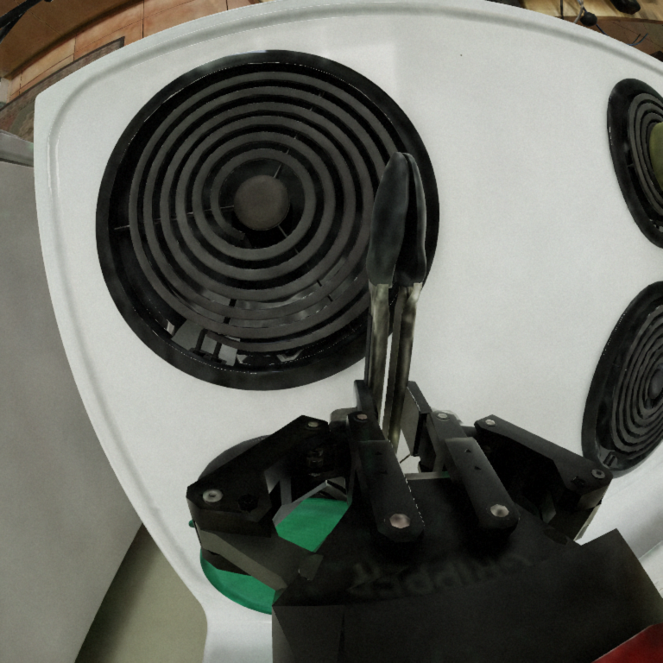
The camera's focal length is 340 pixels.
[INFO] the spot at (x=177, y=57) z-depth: 173 millimetres
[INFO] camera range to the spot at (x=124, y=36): 800 millimetres
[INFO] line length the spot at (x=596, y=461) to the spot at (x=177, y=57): 545 millimetres
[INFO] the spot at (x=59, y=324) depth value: 207 millimetres
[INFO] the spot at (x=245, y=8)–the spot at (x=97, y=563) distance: 702 millimetres
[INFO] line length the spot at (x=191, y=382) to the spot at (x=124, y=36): 1532 millimetres
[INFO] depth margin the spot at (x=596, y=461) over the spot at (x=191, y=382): 43 millimetres
